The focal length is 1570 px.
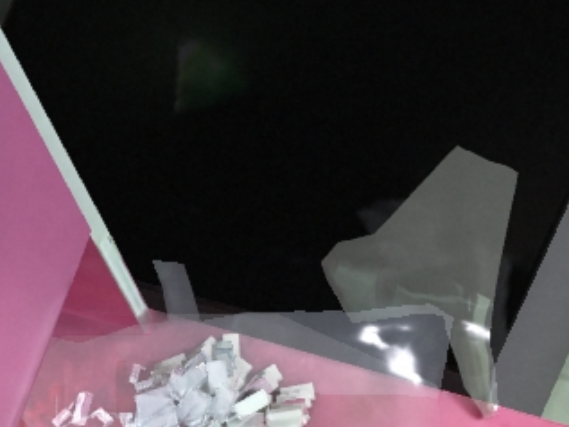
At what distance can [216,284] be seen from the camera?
39.75 inches

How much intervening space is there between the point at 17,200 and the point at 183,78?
37.4cm

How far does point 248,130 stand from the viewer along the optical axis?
1.05 m

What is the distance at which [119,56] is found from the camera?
1.08 m

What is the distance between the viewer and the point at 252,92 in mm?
1062

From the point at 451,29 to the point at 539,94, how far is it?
76mm

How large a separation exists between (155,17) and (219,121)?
9.6 cm

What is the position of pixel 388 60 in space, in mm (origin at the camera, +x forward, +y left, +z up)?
(1061, -70, 103)

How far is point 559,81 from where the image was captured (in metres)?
1.04

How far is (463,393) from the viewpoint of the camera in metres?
1.01

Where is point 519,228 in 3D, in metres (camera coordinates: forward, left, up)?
(1.004, -0.150, -0.010)

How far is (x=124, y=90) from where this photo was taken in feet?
3.52

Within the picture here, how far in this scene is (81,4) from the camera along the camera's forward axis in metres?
1.10

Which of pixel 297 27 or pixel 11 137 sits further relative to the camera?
pixel 297 27

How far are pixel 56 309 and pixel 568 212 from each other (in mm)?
382

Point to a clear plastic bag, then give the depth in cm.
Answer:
[420,261], 95.9 cm

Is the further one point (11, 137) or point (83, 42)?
point (83, 42)
